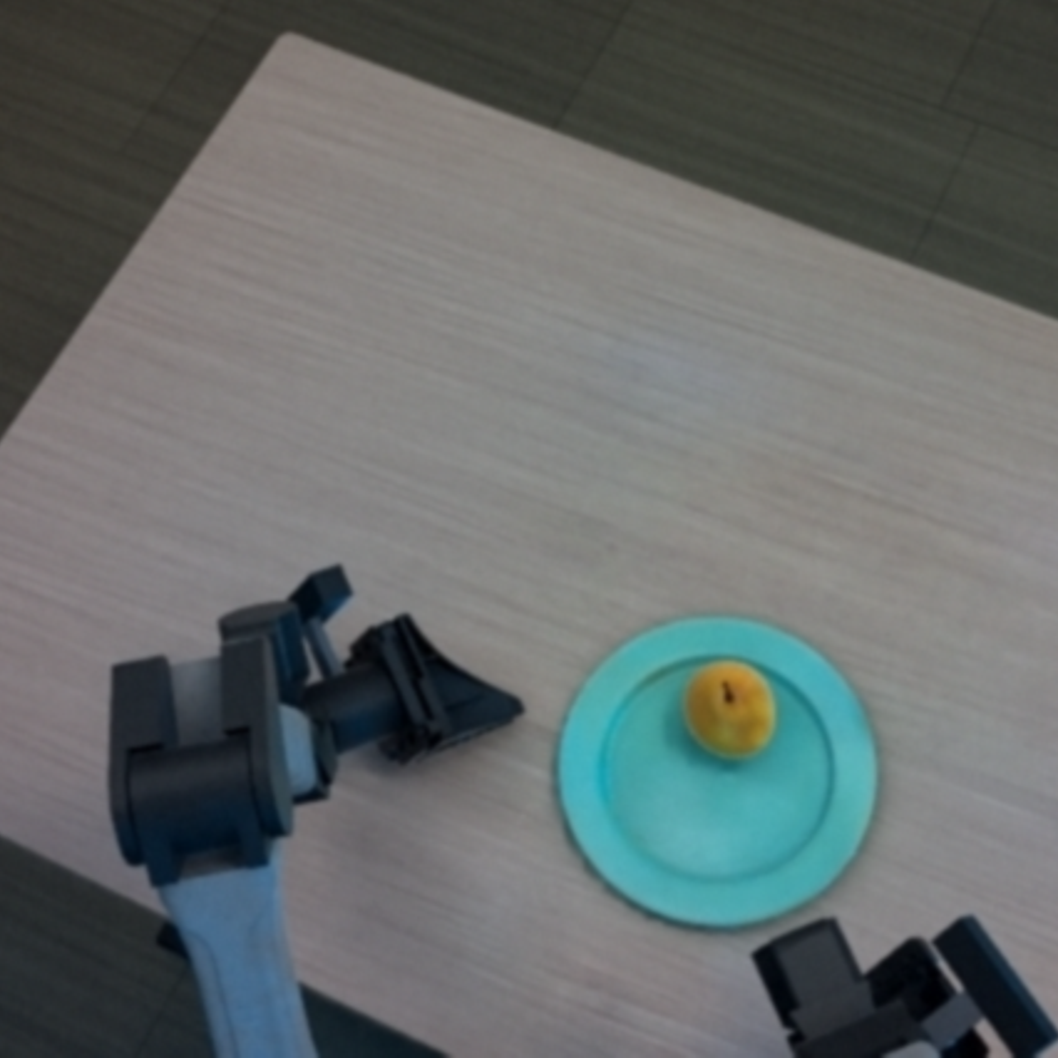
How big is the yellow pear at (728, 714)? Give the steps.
Physical size ≈ 7.2 cm
Opposite edges: (728, 660), (728, 757)
Size in pixels = 757 - 660 = 97 px
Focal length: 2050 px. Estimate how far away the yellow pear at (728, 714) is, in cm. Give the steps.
Distance from the camera = focal length · physical size / size in pixels = 2050 · 7.2 / 97 = 152.2 cm
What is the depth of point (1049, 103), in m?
2.651
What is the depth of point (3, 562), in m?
1.663
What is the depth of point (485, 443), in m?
1.695
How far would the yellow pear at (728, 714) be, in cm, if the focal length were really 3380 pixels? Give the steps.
Distance from the camera = focal length · physical size / size in pixels = 3380 · 7.2 / 97 = 250.9 cm
